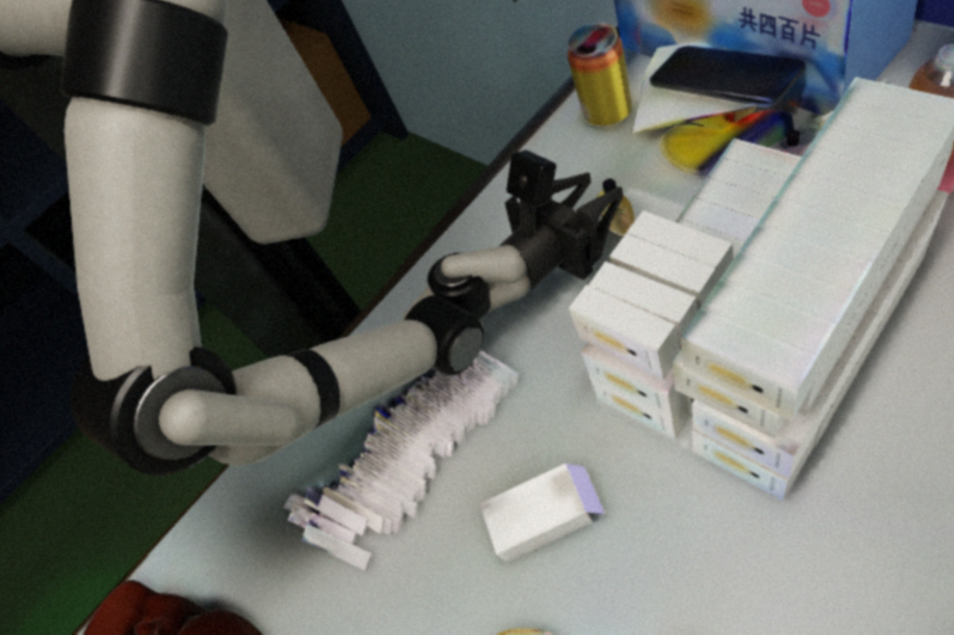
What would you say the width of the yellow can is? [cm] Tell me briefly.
To fit around the yellow can, the fingers should spread 6.6 cm.
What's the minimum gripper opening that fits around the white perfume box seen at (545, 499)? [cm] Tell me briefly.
The white perfume box seen at (545, 499) has a width of 5.8 cm.
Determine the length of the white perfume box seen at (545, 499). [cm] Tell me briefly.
In real life, the white perfume box seen at (545, 499) is about 10.6 cm long.
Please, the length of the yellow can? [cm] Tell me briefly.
Based on the photo, the length of the yellow can is estimated at 12.6 cm.
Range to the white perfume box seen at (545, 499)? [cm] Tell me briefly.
Along the camera's viewing axis, the white perfume box seen at (545, 499) is 70.2 cm out.
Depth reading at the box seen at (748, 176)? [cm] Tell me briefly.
The distance from the camera to the box seen at (748, 176) is 75.8 cm.
